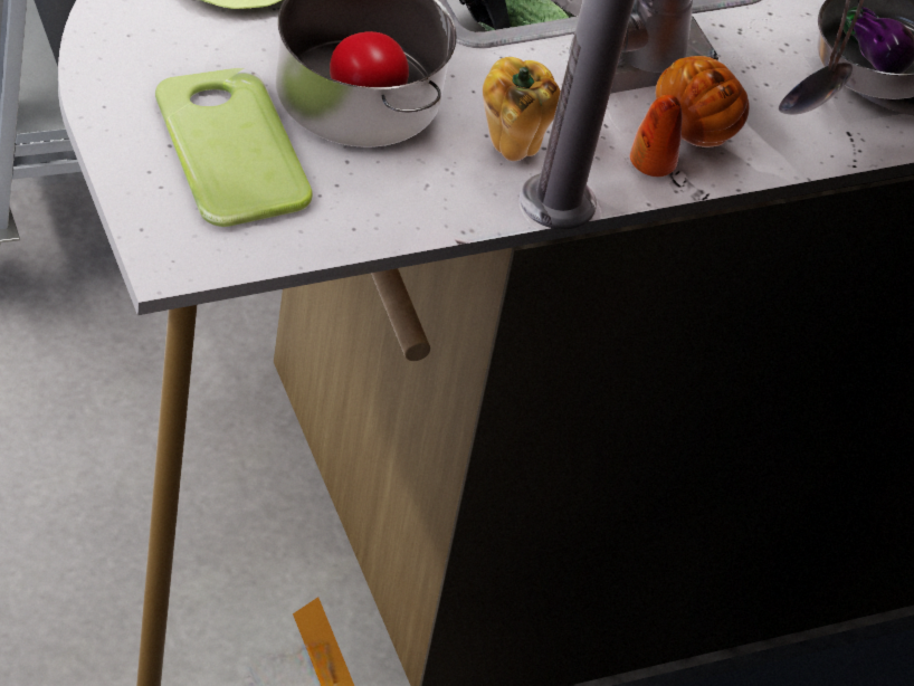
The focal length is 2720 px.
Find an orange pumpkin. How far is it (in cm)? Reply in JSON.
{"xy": [693, 84], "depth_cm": 173.5}
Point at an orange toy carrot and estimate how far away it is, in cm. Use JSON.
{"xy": [658, 133], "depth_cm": 172.2}
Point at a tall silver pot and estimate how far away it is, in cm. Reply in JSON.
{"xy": [408, 112], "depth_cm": 168.7}
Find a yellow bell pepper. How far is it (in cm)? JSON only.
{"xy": [520, 107], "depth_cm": 169.5}
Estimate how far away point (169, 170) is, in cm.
169.9
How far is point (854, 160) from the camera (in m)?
1.78
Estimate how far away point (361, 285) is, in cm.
203.7
